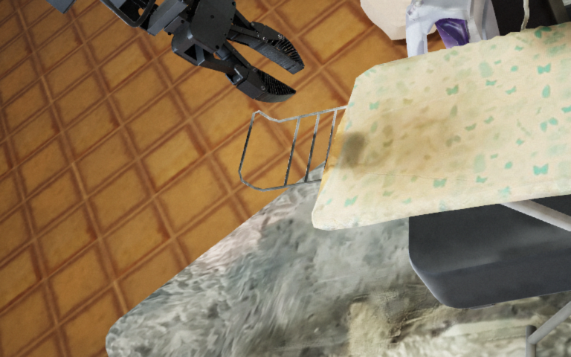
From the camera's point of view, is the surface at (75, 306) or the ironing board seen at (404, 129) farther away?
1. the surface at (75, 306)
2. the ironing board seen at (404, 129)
1.
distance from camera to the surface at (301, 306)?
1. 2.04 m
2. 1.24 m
1.
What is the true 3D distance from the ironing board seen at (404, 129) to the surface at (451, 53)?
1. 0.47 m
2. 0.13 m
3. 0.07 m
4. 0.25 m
2.
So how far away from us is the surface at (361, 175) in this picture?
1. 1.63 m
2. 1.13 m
2.
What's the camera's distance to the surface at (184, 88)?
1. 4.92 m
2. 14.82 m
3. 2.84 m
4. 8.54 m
3.
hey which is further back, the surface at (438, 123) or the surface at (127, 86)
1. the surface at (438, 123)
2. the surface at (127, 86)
2.
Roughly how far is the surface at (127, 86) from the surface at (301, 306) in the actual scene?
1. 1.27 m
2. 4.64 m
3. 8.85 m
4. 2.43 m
1.
